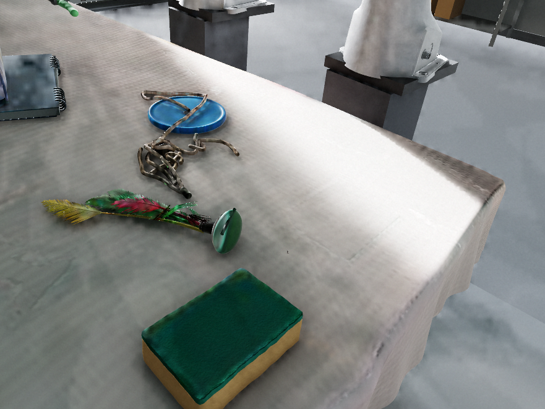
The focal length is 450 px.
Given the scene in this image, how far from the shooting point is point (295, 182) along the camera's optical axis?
51.8 centimetres

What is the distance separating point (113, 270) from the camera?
38.3 cm

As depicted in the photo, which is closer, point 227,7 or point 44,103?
point 44,103

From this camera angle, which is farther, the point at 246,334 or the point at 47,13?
the point at 47,13

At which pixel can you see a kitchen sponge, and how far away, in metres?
[223, 336], 0.301 metres

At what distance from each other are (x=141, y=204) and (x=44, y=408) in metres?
0.192

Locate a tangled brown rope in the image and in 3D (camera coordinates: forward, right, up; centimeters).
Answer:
[188,114], at (60.0, -11.2, 12.0)

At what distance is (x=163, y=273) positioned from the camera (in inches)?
15.16

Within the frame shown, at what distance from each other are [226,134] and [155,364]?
1.169 feet

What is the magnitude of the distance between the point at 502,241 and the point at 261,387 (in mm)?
1619

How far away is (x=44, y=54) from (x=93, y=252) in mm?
484

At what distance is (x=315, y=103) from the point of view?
0.694 m

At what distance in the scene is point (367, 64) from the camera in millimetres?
774

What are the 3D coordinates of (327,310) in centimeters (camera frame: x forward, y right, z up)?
(36.7, 4.5, -8.6)

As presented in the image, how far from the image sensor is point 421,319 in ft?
1.343

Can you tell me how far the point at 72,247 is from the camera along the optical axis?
40.1 cm

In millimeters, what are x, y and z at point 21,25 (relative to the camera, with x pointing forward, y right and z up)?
(889, -498, 356)

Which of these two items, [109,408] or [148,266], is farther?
[148,266]

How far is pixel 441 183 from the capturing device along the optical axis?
539 mm
